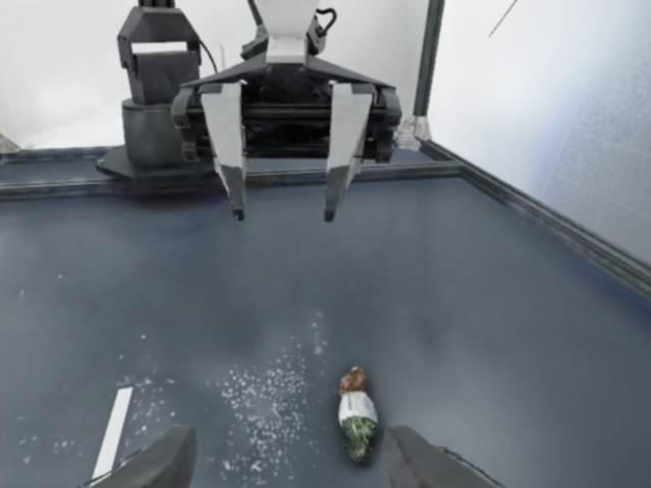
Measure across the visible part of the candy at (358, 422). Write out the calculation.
True size: about 5.6 cm
Edge pixels: (349, 371), (366, 461)
Size in pixels = sqrt((366 - 349)^2 + (461 - 371)^2) = 92 px
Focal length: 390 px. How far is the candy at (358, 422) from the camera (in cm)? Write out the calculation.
Depth = focal length * true size / size in pixels = 390 * 5.6 / 92 = 23.7 cm
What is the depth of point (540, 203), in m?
0.459
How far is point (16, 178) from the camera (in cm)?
61.6
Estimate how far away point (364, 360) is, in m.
0.276
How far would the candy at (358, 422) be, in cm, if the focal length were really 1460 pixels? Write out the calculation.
Depth = focal length * true size / size in pixels = 1460 * 5.6 / 92 = 88.9 cm
